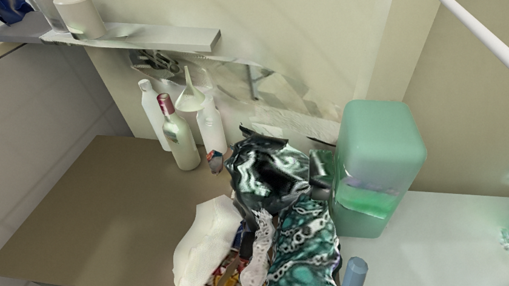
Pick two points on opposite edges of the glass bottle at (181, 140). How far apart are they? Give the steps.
Real span ≈ 7.9 cm
Edge pixels: (169, 145), (192, 136)
Apparent span = √((192 - 169)² + (145 - 136)²) = 25 px
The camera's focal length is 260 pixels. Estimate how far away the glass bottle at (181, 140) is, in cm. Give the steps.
Depth = focal length · real span / apparent span = 260 · 7.9 / 25 = 82.2 cm
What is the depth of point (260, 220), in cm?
71.2
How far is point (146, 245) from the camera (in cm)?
76.4
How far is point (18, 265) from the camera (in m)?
0.723
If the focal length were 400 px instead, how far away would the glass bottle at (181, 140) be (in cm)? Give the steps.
Depth = focal length · real span / apparent span = 400 · 7.9 / 25 = 126.4 cm
